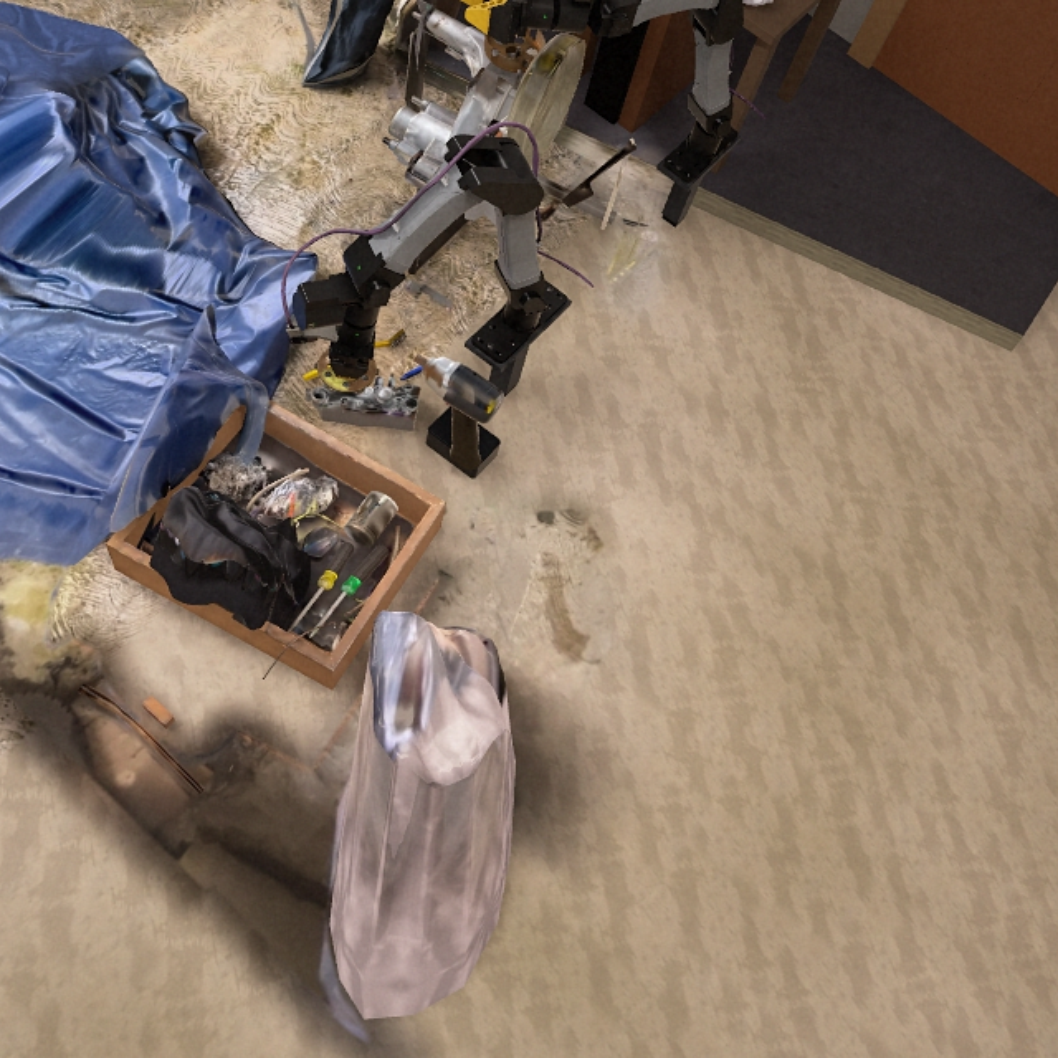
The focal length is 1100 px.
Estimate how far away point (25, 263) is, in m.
1.93
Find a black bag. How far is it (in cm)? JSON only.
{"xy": [248, 557], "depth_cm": 163.4}
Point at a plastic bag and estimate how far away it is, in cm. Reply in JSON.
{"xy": [412, 721], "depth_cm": 158.4}
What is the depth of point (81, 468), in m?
1.81
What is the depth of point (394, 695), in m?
1.58
